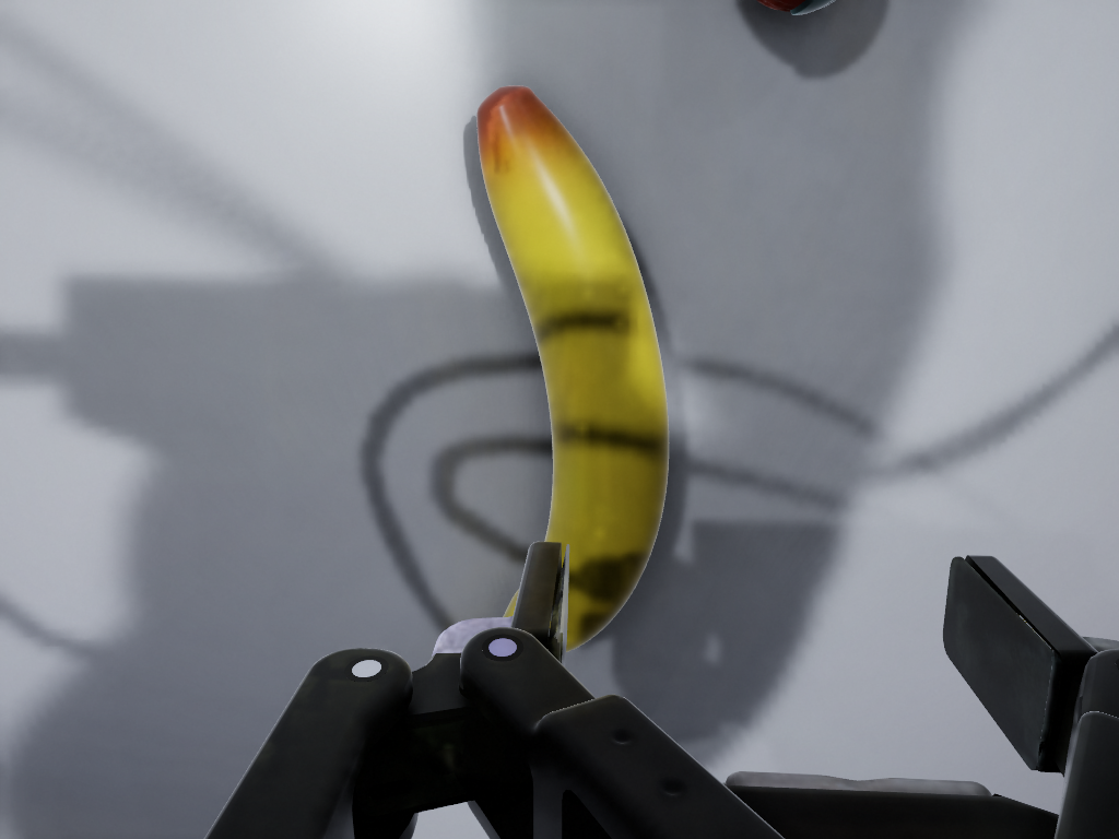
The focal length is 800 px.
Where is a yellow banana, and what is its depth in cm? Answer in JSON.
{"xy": [596, 380], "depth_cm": 22.0}
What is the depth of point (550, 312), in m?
0.22
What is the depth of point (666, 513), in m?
0.28
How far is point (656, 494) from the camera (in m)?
0.24
